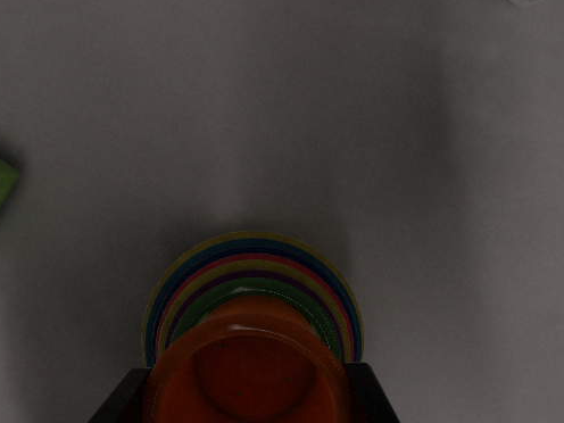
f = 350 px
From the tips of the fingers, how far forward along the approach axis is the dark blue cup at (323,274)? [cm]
3.3 cm
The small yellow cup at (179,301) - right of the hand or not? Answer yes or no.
No
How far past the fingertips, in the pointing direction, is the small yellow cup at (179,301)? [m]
0.025 m
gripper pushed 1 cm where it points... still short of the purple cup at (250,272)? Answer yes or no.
Yes
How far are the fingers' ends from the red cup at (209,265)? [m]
0.044 m
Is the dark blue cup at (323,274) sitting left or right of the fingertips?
Right
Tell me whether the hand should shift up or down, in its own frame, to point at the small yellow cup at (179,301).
Up
